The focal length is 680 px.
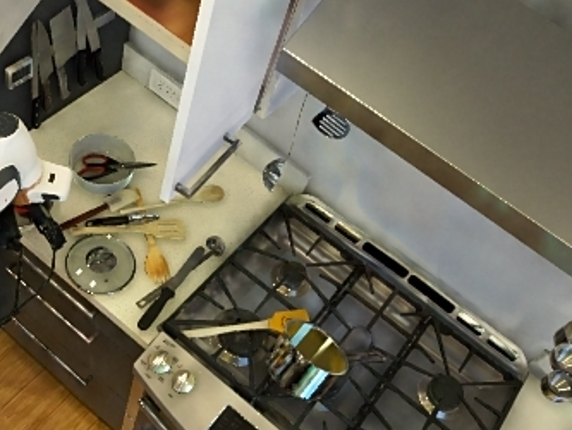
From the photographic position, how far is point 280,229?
1886 millimetres

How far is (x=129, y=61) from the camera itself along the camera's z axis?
6.648 ft

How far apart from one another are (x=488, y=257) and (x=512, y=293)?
0.373 ft

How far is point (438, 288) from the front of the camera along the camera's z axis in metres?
1.822

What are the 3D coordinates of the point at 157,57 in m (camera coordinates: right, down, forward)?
(-0.382, -0.461, 1.976)

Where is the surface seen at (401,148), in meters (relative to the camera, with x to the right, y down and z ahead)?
(0.164, -0.096, 1.015)

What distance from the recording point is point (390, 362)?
1.780 meters

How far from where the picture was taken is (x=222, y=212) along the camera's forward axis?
1.865 metres

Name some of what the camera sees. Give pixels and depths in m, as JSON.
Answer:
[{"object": "spatula", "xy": [277, 319], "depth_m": 1.656}, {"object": "pot", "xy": [315, 353], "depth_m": 1.632}]

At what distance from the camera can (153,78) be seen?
6.560 feet

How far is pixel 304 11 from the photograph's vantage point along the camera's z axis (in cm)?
119.6

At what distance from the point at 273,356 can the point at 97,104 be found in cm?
94.6

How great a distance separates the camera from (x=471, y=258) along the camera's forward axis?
5.732 feet

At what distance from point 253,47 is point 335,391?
0.892m
